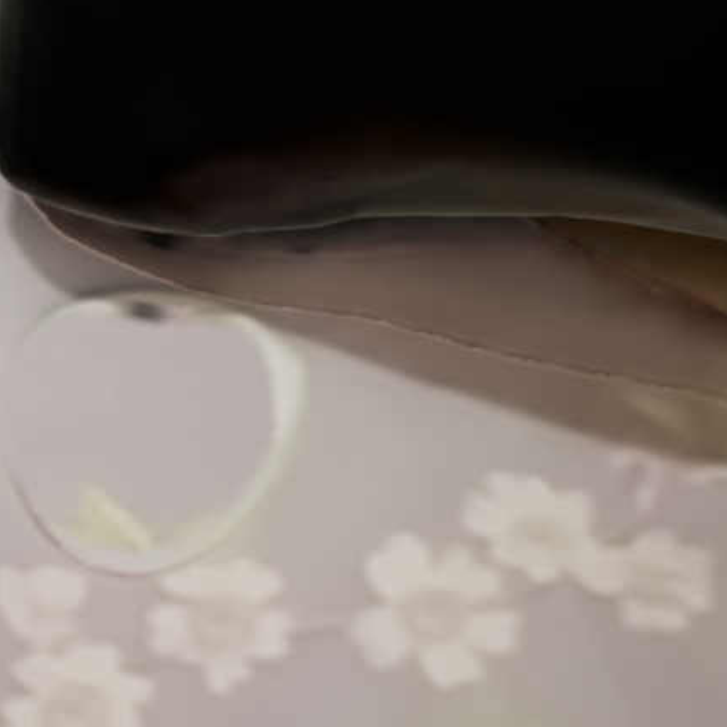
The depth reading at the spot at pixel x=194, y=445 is 210 mm.
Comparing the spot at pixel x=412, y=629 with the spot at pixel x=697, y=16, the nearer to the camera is the spot at pixel x=697, y=16.
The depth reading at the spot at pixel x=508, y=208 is 210 mm.
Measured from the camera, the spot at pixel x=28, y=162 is 206 mm away.
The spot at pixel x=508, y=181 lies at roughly 195 mm from the camera.
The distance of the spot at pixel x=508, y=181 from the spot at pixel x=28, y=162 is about 89 mm.
